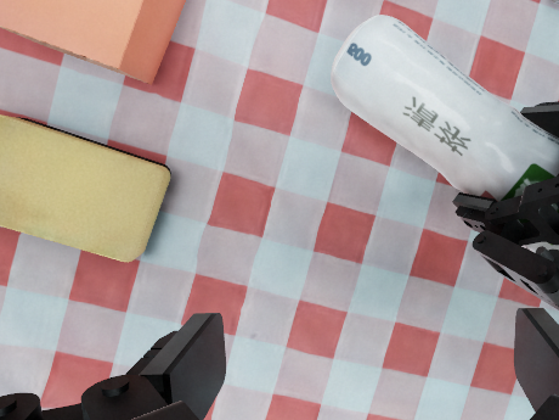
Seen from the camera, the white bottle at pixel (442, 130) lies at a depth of 26 centimeters.
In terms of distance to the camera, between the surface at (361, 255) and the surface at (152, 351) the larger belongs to the surface at (361, 255).
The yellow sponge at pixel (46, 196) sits 36 centimeters from the camera.
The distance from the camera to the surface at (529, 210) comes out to 22 centimeters.
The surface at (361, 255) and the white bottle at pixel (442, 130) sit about 15 centimeters from each other.
